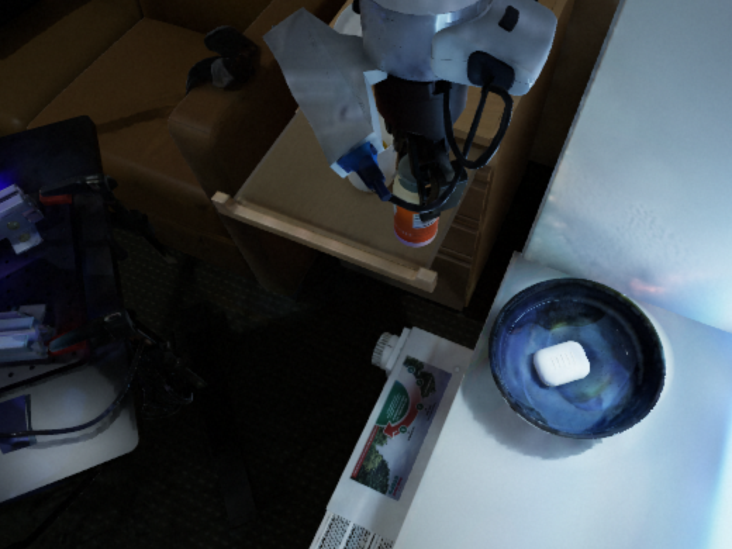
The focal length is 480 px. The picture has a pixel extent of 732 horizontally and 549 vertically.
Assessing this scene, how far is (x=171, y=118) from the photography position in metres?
0.93

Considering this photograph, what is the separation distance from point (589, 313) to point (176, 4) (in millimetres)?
1373

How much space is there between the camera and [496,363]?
0.51 meters

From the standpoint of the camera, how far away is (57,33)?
1.46 m

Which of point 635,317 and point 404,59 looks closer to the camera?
point 404,59

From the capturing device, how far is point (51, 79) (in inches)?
54.52

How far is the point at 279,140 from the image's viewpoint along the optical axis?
891mm

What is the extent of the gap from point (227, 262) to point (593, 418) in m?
1.15

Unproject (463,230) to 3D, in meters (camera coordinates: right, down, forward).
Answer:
(0.209, -0.090, 1.007)

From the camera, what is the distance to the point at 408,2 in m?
0.29

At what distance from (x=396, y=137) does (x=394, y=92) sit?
96 mm

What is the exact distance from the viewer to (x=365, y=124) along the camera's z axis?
309 mm

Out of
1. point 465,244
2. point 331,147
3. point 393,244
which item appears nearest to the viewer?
point 331,147

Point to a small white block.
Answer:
[573,363]

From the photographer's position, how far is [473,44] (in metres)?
0.30

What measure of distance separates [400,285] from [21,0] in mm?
1286

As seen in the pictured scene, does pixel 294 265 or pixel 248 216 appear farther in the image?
pixel 294 265

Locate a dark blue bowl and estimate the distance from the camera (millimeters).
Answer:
[631,346], 530 millimeters

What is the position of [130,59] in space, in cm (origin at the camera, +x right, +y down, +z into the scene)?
(-60.3, -55.1, 138.2)
